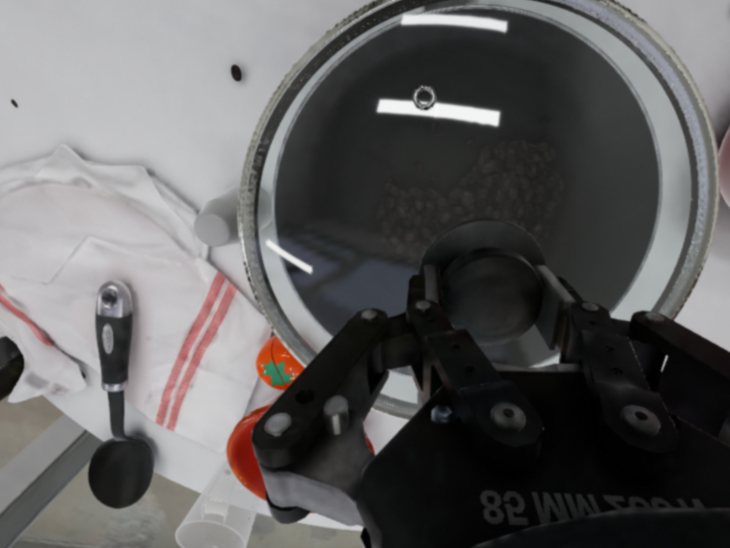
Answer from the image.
<question>Please say if the clear measuring cup is on the left or right of the tool.</question>
<answer>left</answer>
<question>How far ahead, along the approach direction, is the clear measuring cup from the gripper fingers?</question>
<answer>~102 mm</answer>
